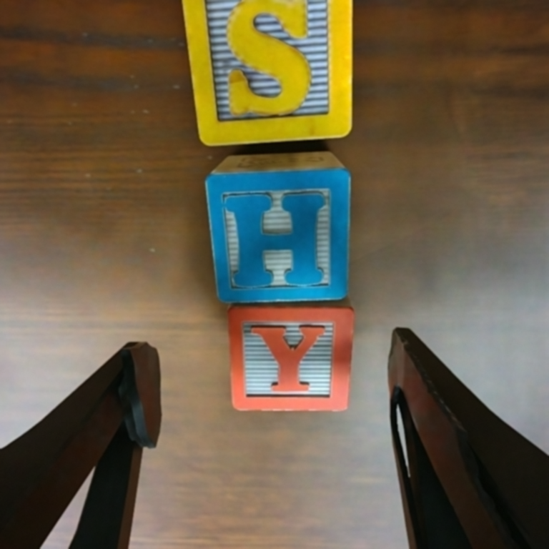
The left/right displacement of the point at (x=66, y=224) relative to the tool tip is 57 millimetres to the left.
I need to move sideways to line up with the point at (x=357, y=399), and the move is 30 millimetres to the right.
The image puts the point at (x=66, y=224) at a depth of 122 millimetres.
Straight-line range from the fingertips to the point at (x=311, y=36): 68 millimetres.
